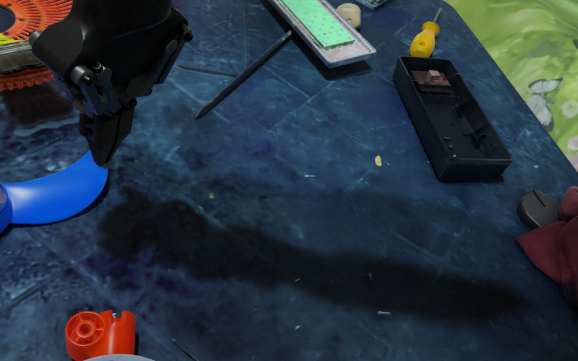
* **depth at the black plastic box at (x=458, y=119):** 59.8 cm
* **estimated depth of the spot at pixel (x=454, y=124):** 58.9 cm
* **depth of the spot at pixel (x=518, y=21):** 128.4 cm
* **real distance the spot at pixel (x=227, y=89) to the long dark rod at (x=207, y=106):** 3.9 cm
* **which farther the spot at pixel (x=497, y=42) vs the long dark rod at (x=207, y=106):** the spot at pixel (x=497, y=42)
